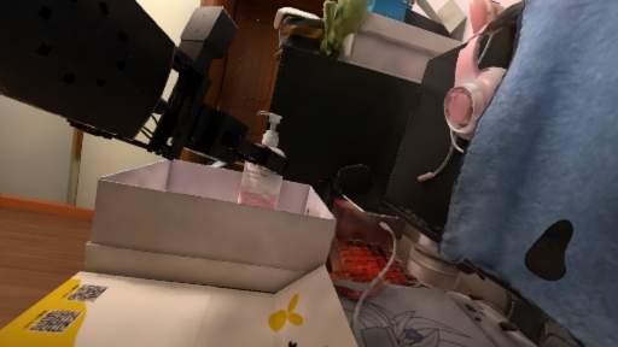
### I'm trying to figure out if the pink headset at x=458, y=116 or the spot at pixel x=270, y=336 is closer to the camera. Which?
The spot at pixel x=270, y=336 is closest.

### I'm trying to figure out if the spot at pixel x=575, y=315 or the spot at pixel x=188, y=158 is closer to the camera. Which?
The spot at pixel x=575, y=315 is closest.

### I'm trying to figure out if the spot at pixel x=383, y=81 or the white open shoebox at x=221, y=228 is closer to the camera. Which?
The white open shoebox at x=221, y=228 is closest.

